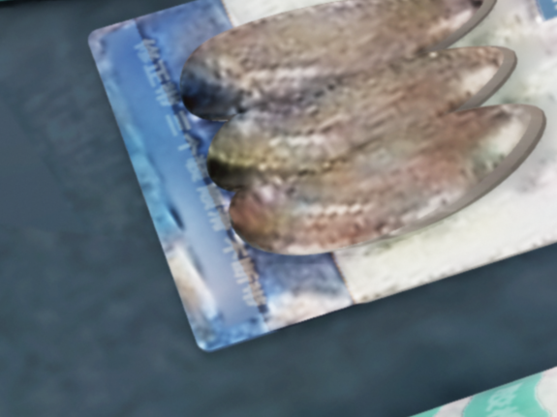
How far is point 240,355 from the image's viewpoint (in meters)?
0.78

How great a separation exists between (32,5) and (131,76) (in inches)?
1.80

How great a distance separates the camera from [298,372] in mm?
774

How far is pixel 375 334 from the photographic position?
0.78 m

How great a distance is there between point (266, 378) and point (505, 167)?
4.12 inches

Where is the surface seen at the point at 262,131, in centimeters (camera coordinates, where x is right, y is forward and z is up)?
(-0.5, 79.3, 2.5)

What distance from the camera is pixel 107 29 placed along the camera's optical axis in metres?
0.82

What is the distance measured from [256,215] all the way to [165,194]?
0.116 ft

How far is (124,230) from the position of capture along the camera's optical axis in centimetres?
79.6

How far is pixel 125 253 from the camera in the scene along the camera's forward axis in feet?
2.60

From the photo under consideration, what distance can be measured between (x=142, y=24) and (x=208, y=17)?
22 millimetres

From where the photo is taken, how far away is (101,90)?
2.684 ft

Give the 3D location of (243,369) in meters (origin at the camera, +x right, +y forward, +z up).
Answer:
(-0.011, 0.775, -0.051)

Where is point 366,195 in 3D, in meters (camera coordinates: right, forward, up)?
(0.028, 0.782, 0.004)

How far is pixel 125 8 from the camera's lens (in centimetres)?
83.1

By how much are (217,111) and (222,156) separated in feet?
0.06

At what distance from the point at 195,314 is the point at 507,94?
129 millimetres

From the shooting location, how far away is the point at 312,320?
78.1 centimetres
